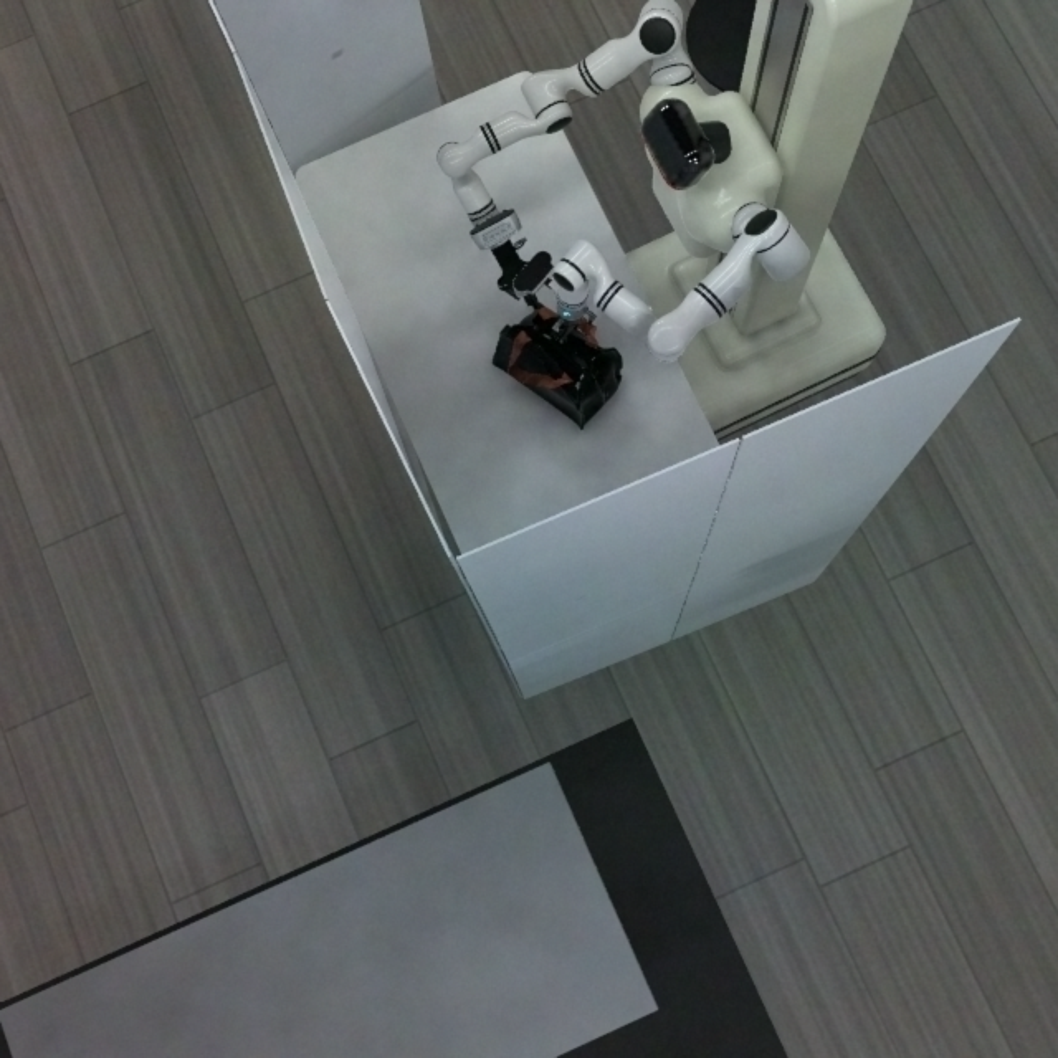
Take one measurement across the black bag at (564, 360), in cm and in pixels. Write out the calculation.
Physical span ≈ 26.4 cm
Edge pixels: (515, 324), (613, 395)
Span in pixels = √((613 − 515)² + (395 − 324)²) = 121 px
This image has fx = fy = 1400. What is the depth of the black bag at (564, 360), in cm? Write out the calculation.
Depth = focal length × physical span / span in pixels = 1400 × 26.4 / 121 = 305.5 cm
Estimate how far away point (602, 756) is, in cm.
354.5
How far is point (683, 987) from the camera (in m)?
3.416
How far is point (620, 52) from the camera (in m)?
2.566
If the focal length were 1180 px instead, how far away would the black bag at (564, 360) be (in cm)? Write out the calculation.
Depth = focal length × physical span / span in pixels = 1180 × 26.4 / 121 = 257.5 cm
